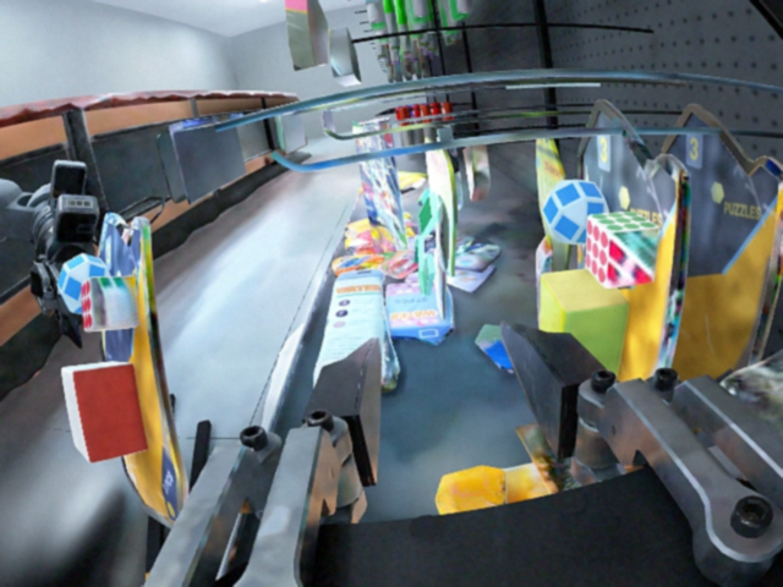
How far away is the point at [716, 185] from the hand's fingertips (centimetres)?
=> Around 22.4 centimetres, I'd say.
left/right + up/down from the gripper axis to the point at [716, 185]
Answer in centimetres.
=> The in-plane displacement from the gripper axis to the point at [716, 185] amounts to 19.6 centimetres to the right and 6.6 centimetres up.
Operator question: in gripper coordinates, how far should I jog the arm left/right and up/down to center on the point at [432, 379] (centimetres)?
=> Aligning the claw with the point at [432, 379] in the gripper's frame takes 2.2 centimetres to the right and 15.1 centimetres down.
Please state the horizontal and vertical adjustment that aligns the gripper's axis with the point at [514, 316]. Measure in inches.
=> Go 5.3 inches to the right and 4.5 inches down.
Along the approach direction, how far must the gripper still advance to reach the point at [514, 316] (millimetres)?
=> Approximately 351 millimetres.
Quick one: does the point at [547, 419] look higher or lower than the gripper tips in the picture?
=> In the picture, the point at [547, 419] appears lower than the gripper tips.
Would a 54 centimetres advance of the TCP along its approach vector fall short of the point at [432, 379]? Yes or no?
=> no
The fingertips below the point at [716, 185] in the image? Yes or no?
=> Yes.
